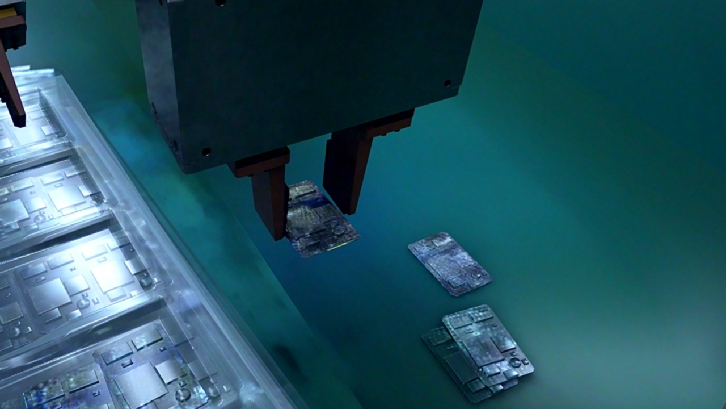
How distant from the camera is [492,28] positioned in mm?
831

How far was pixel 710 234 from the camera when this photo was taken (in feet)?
1.795

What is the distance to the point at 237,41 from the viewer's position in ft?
0.863

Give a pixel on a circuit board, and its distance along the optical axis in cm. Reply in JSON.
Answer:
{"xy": [140, 357], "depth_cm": 34.9}

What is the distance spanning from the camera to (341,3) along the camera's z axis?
27.6cm

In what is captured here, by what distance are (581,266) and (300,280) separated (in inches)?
8.04

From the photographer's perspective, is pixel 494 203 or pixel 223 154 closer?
pixel 223 154

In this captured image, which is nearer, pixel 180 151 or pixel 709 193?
pixel 180 151

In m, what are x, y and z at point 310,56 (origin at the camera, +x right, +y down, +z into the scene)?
(-0.021, -0.060, 0.287)

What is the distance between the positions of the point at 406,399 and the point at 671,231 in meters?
0.267

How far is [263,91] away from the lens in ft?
0.940

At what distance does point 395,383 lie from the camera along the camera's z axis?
42.9 cm

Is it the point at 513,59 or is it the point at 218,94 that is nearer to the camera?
the point at 218,94

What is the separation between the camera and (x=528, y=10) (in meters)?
0.875

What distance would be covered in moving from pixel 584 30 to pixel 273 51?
649mm

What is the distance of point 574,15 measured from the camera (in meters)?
0.868

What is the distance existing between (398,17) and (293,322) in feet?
0.776

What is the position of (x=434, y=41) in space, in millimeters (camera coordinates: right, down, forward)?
(32, -74, 319)
